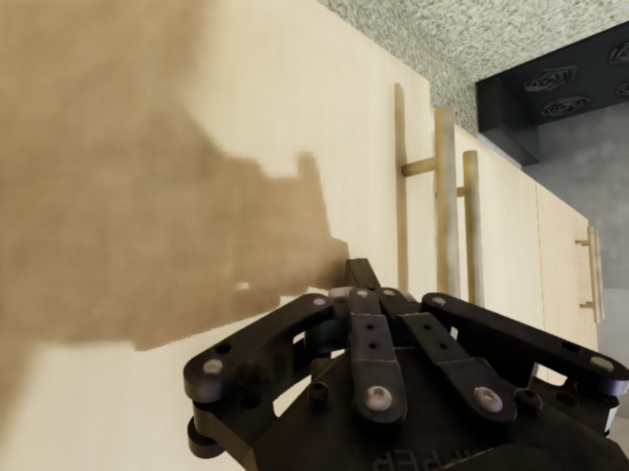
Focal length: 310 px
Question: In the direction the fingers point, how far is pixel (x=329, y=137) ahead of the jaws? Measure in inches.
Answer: ~1.1 inches

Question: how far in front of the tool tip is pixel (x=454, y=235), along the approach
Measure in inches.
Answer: ~0.8 inches

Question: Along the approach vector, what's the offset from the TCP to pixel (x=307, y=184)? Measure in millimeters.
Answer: ~7 millimeters

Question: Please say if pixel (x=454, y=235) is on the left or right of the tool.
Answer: right

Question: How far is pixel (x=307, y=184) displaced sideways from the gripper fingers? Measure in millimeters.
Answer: left 26 millimeters

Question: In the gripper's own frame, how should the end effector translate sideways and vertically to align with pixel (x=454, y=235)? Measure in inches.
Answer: right 2.5 inches; up 0.6 inches

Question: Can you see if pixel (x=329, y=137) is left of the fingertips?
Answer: yes

